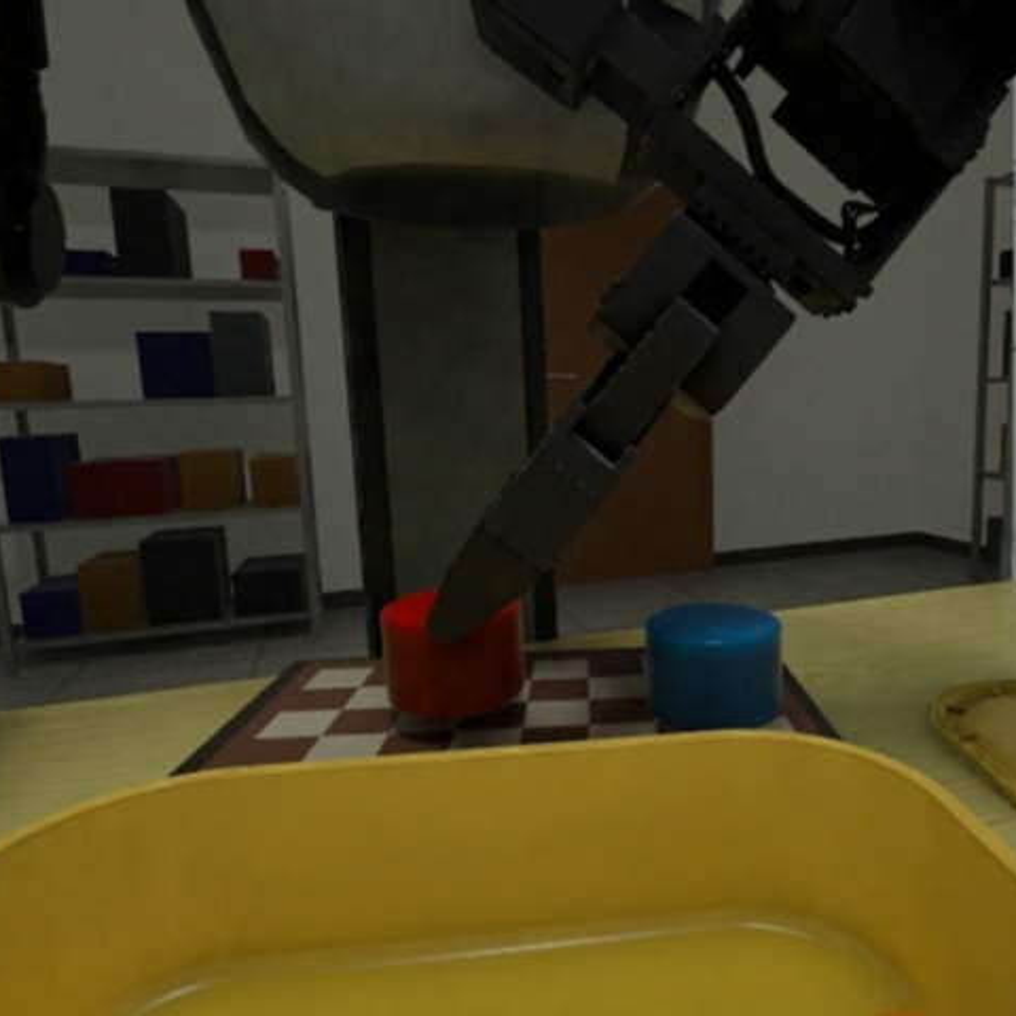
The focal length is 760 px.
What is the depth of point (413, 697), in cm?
28.2
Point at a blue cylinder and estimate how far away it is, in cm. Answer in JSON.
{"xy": [710, 663], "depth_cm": 28.0}
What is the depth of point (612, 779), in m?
0.230
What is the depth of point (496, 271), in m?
0.560
